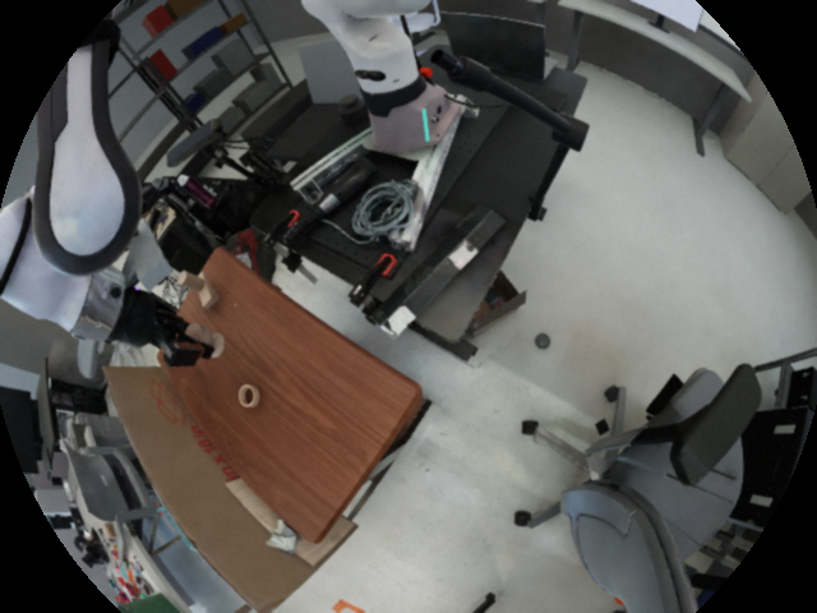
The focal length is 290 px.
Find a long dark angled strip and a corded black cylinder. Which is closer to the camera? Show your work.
Long dark angled strip: pixel (395, 309), depth ≈ 48.0 cm
Corded black cylinder: pixel (333, 197), depth ≈ 54.9 cm
Compare the depths: 48.0 < 54.9
Answer: long dark angled strip
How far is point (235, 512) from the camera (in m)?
0.342
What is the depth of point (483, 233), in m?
0.491
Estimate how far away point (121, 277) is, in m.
0.207
